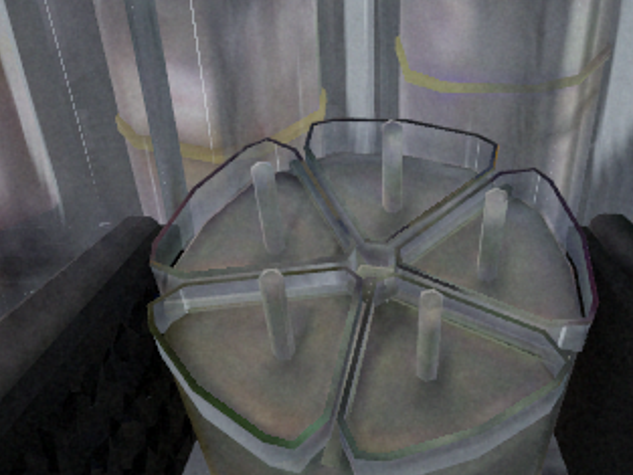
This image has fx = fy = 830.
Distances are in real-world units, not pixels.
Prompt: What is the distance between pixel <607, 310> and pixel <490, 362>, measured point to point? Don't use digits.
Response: eleven millimetres

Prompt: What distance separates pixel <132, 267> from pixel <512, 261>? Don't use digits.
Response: thirty-five millimetres

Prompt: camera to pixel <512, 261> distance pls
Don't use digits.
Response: seventy-eight millimetres

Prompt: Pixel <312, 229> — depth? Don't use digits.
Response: eighty-two millimetres

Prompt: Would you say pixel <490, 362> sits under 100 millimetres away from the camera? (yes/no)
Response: yes

